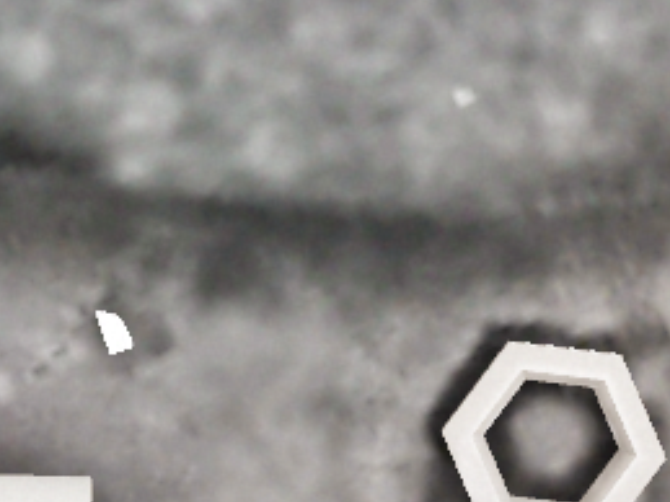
[request] Are the camera and the hexagonal ring at x=640, y=456 separated by more than 30cm?
[reply] nope
[request] Tell me the distance between the hexagonal ring at x=640, y=456 and the spot at pixel x=627, y=384. (Unit: centimetres) Tell me briefly.
[reply] Straight line: 0.5cm.
[request] What's the as-the-crow-flies distance from the spot at pixel x=73, y=490 to the spot at pixel x=495, y=402? (Unit: centimetres) Tell me briefly.
[reply] roughly 2.8cm
[request] How far is the spot at pixel x=616, y=366 from where the picture was taken? (Unit: centimetres) Answer in a sentence.
[reply] I'd estimate 11.2cm.
[request] What's the range from the camera to the spot at pixel x=495, y=402? (Unit: centimetres) Tell me briefly.
[reply] Looks like 11.2cm.
[request] Guess how far the spot at pixel x=73, y=490 is from the lens. (Unit: centimetres) Tell me briefly.
[reply] Somewhere near 11.3cm.
